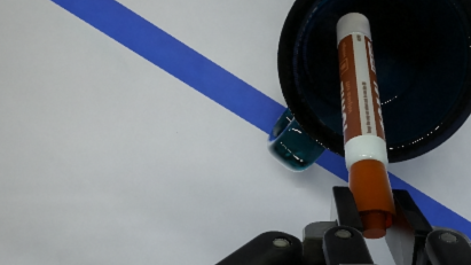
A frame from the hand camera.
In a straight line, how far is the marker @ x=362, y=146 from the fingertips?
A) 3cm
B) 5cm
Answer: A
